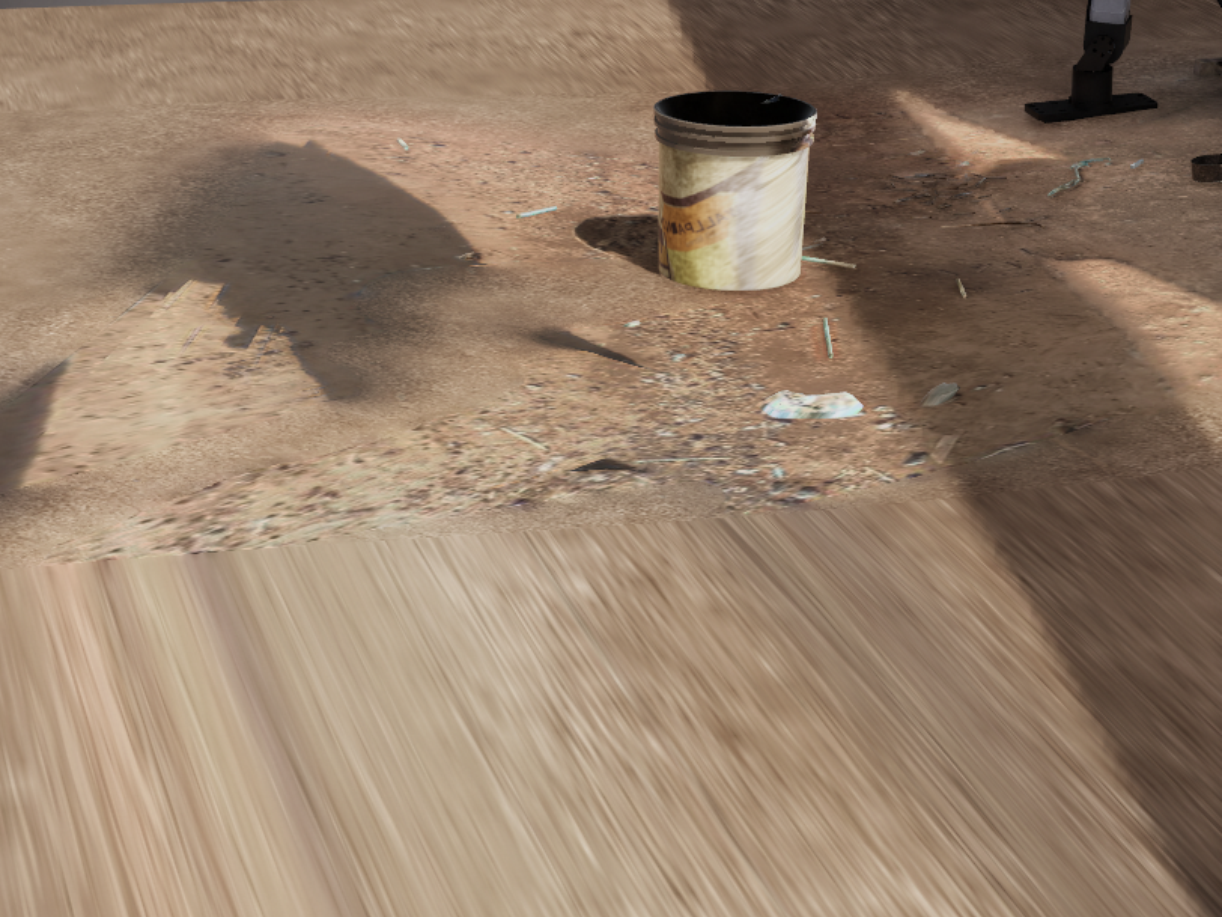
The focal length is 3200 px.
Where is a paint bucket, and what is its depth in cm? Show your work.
Location: (720, 143)
Opposite edges: (659, 190), (806, 190)
Apparent size = 806 - 659 = 147 px
Real size ≈ 19.4 cm
Distance = focal length × real size / apparent size = 3200 × 19.4 / 147 = 422.3 cm
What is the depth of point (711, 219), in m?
4.191
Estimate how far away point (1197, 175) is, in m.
4.599
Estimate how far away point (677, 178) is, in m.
4.204
